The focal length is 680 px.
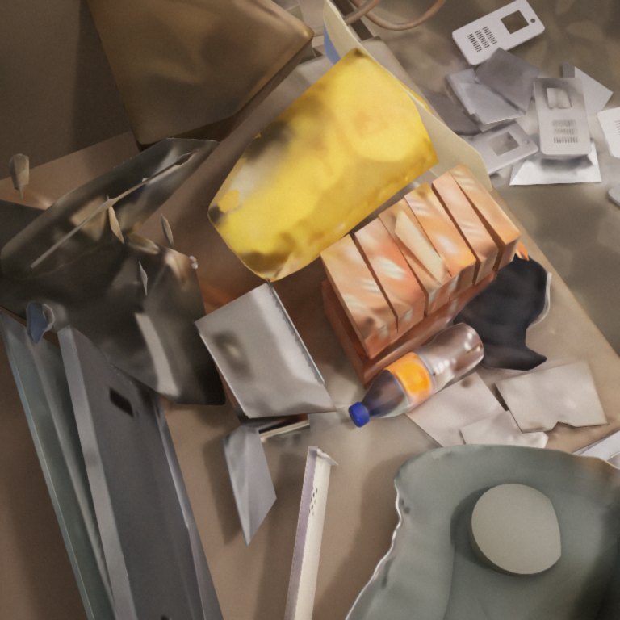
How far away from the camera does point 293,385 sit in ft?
2.391

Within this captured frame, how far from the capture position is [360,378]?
0.838 meters

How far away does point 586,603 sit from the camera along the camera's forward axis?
2.143ft

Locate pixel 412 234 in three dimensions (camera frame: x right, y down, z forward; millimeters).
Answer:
(115, -84, 763)

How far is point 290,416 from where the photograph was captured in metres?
0.777

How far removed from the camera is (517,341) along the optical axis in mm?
826

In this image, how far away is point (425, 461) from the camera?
0.728 m

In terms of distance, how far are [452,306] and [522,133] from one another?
133.9 centimetres

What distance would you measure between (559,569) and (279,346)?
0.358 m

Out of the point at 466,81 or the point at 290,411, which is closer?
the point at 290,411

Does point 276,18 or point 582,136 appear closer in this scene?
point 276,18

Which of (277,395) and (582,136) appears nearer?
(277,395)

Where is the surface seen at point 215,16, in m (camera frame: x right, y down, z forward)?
(-0.129, -0.402, 0.936)

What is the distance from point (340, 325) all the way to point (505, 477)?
0.842 feet

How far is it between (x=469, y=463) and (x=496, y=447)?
0.036 m

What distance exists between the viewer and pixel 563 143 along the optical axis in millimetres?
1937

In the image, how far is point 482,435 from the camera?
79.5cm
